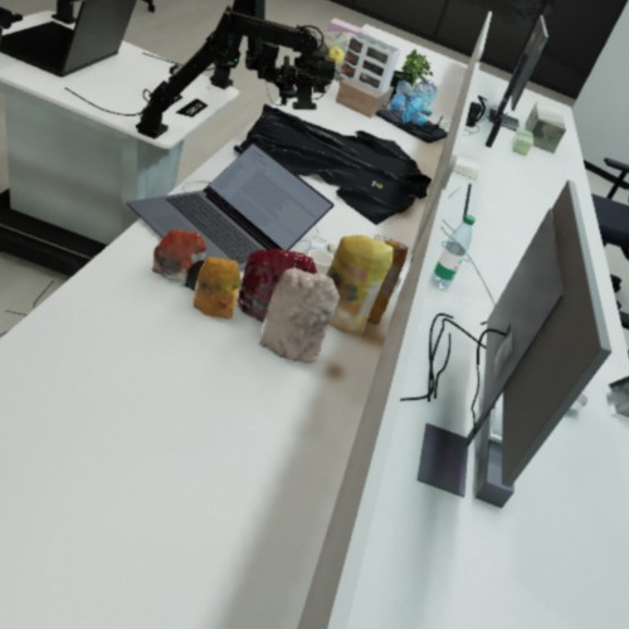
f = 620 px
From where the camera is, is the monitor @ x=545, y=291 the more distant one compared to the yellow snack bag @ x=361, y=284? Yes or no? no
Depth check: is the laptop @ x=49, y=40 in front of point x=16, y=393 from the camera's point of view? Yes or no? no
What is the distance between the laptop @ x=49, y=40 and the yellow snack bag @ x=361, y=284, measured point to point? Just about 5.3 feet.
